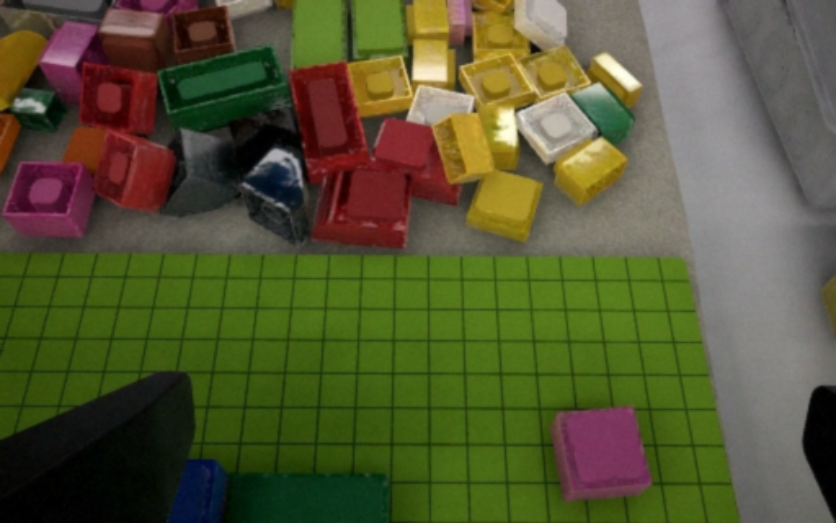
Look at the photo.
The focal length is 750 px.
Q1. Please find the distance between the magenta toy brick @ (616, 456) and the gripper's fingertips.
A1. 20.6 centimetres away.

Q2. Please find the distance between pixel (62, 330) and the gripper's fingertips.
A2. 29.5 centimetres away.

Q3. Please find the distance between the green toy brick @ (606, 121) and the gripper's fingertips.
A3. 32.2 centimetres away.

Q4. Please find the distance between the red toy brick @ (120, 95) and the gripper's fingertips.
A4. 34.5 centimetres away.

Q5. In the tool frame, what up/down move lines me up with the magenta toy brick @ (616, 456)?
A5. Move the gripper 11.2 centimetres down.

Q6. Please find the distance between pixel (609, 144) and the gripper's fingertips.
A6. 31.1 centimetres away.

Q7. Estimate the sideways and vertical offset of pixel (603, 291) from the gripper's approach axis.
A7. To center pixel (603, 291) on the tool axis, the gripper moves 7.1 centimetres right and 7.4 centimetres down.

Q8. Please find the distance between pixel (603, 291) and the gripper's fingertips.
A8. 26.3 centimetres away.

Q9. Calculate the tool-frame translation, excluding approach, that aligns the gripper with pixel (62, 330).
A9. The gripper should go 18.0 centimetres left and 8.6 centimetres down.

